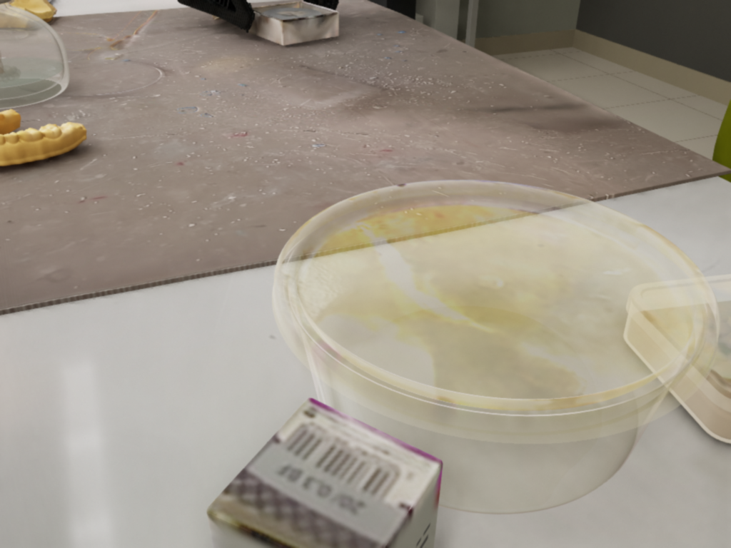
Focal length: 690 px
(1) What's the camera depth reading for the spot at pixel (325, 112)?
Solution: approximately 0.388 m
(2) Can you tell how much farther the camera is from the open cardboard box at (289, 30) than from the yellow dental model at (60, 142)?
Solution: approximately 0.184 m
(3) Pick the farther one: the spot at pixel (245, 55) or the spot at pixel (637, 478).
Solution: the spot at pixel (245, 55)
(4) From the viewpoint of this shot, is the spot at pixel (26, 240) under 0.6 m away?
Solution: yep
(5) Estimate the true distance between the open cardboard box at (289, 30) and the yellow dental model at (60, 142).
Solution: approximately 0.235 m
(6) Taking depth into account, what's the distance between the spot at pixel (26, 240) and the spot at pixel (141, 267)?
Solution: approximately 0.052 m
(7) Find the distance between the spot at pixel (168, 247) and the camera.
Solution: approximately 0.257 m
